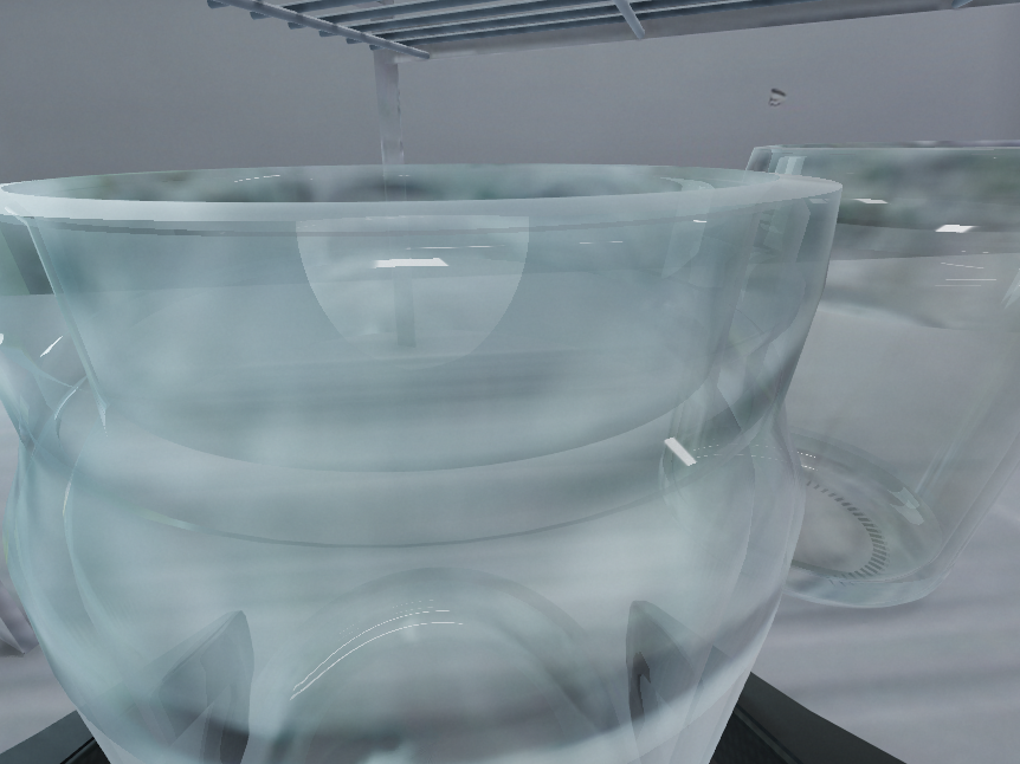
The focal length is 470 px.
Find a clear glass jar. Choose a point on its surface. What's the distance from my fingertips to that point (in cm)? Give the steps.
Where the fingertips would meet: at (434, 642), depth ≈ 9.1 cm
Clear glass jar: at (304, 485), depth ≈ 2.0 cm
Forward = object depth − fingertip depth = 2.0 − 9.1 = -7.1 cm
Right of the fingertips ≈ -0.3 cm
Down from the fingertips ≈ -4.3 cm
Total distance = √(forward² + right² + down²) = √((-7.1)² + (-0.3)² + (-4.3)²) = 8.3 cm
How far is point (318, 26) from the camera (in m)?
0.153
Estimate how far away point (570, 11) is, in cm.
15.8
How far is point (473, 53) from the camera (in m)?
0.209
